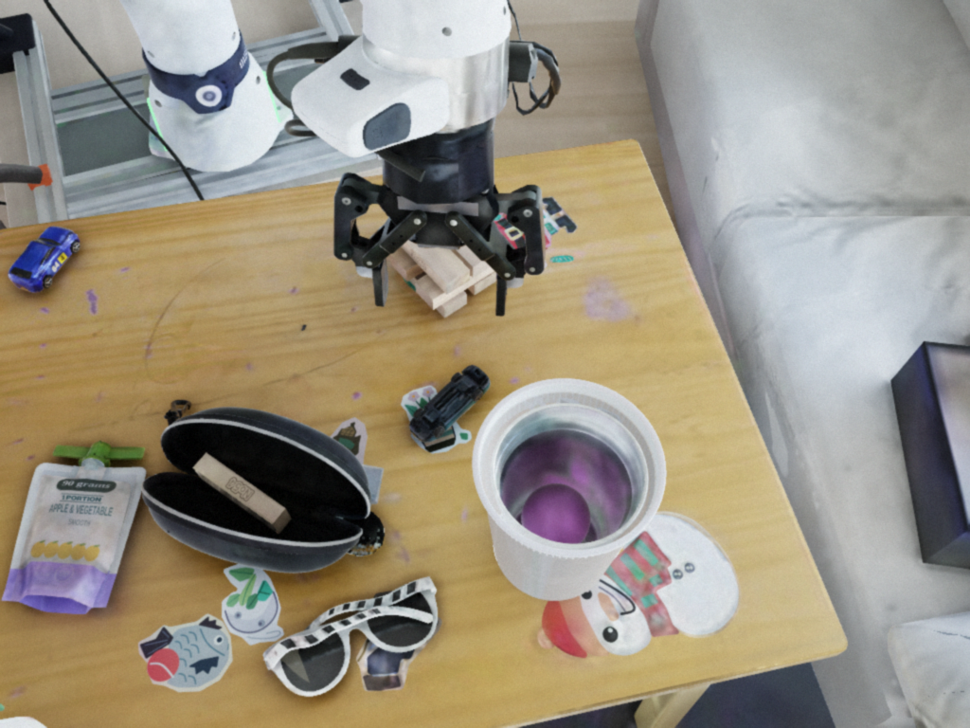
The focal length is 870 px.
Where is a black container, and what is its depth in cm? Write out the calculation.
Pixel: (229, 432)
Opposite edges: (166, 458), (340, 517)
Size in pixels = √((340 − 166)² + (517 − 458)²) = 184 px
Actual size ≈ 14.0 cm
Depth = focal length × actual size ÷ size in pixels = 870 × 14.0 ÷ 184 = 66.2 cm
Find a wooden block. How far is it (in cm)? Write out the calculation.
Pixel: (216, 474)
Opposite edges: (198, 461), (286, 524)
Size in pixels = √((286 − 198)² + (524 − 461)²) = 108 px
Actual size ≈ 7.9 cm
Depth = focal length × actual size ÷ size in pixels = 870 × 7.9 ÷ 108 = 63.6 cm
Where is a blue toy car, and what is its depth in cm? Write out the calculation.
Pixel: (50, 250)
Opposite edges: (20, 289), (67, 229)
Size in pixels = √((67 − 20)² + (289 − 229)²) = 76 px
Actual size ≈ 6.5 cm
Depth = focal length × actual size ÷ size in pixels = 870 × 6.5 ÷ 76 = 74.4 cm
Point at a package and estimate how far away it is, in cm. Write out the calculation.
Pixel: (65, 524)
Opposite edges: (55, 612), (93, 458)
Size in pixels = √((93 − 55)² + (612 − 458)²) = 159 px
Actual size ≈ 11.1 cm
Depth = focal length × actual size ÷ size in pixels = 870 × 11.1 ÷ 159 = 60.7 cm
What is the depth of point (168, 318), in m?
0.746
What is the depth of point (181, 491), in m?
0.655
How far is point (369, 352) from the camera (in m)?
0.731
